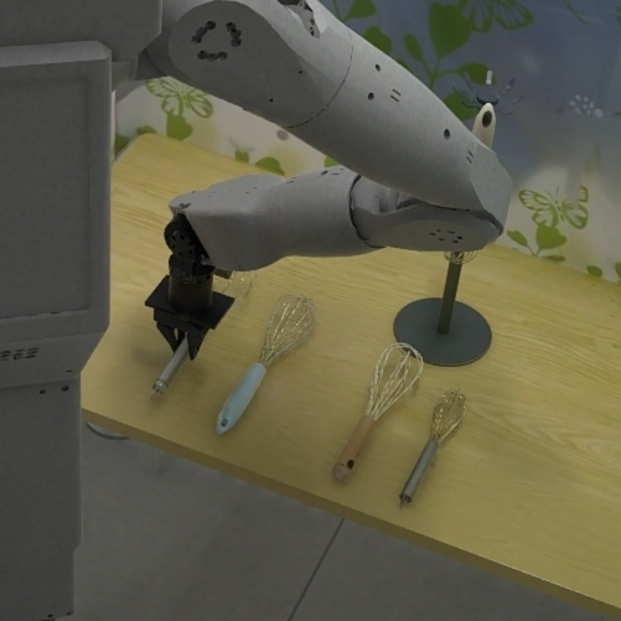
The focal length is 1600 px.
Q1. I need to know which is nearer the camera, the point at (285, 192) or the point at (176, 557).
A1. Pretty sure it's the point at (285, 192).

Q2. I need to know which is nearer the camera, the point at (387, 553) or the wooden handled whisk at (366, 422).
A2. Pretty sure it's the wooden handled whisk at (366, 422).

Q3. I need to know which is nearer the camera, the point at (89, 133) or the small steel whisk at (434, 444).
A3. Pretty sure it's the point at (89, 133).

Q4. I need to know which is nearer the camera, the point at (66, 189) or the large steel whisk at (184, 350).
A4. Pretty sure it's the point at (66, 189).

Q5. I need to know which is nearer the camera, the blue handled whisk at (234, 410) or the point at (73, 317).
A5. Pretty sure it's the point at (73, 317).

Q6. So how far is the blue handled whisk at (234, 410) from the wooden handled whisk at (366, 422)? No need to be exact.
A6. Approximately 0.2 meters.

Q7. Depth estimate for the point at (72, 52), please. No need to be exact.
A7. Somewhere near 1.1 meters.

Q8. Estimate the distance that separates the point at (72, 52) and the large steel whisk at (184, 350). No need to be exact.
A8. Around 1.0 meters, point to point.

